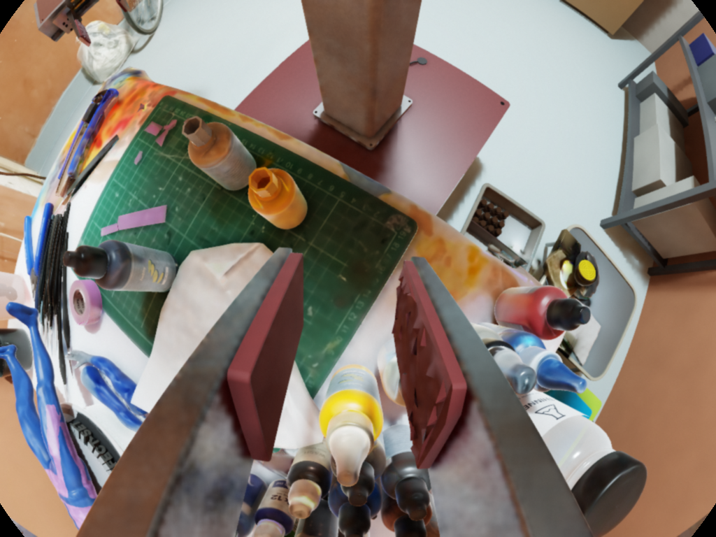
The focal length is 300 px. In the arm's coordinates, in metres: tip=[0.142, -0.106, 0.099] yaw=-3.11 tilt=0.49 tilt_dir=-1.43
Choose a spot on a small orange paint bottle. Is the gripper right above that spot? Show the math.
Small orange paint bottle: at (285, 208)
Where the gripper would land: (357, 293)
Gap right in the image ≈ -0.046 m
Gap up in the image ≈ 0.047 m
Image right, in the arm's axes = (cos(yaw), sin(yaw)) = (cos(-3.11), sin(-3.11)) = (-1.000, -0.032)
Image up, in the arm's axes = (-sin(yaw), cos(yaw)) = (0.032, -1.000)
Move = gap right × image right + gap up × image up = -0.046 × (-1.000, -0.032) + 0.047 × (0.032, -1.000) = (0.048, -0.046) m
Goal = tip + move = (0.142, -0.106) + (0.048, -0.046) = (0.190, -0.152) m
Length of the move = √(0.048² + (-0.046)²) = 0.066 m
Lined up (within 0.02 m)? 0.066 ≥ 0.02, so no
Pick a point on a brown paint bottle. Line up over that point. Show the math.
Brown paint bottle: at (228, 160)
Where the gripper would land: (357, 293)
Gap right in the image ≈ -0.091 m
Gap up in the image ≈ 0.080 m
Image right, in the arm's axes = (cos(yaw), sin(yaw)) = (cos(-3.11), sin(-3.11)) = (-1.000, -0.032)
Image up, in the arm's axes = (-sin(yaw), cos(yaw)) = (0.032, -1.000)
Move = gap right × image right + gap up × image up = -0.091 × (-1.000, -0.032) + 0.080 × (0.032, -1.000) = (0.094, -0.077) m
Goal = tip + move = (0.142, -0.106) + (0.094, -0.077) = (0.236, -0.183) m
Length of the move = √(0.094² + (-0.077)²) = 0.122 m
Already lined up (within 0.02 m)? 0.122 ≥ 0.02, so no
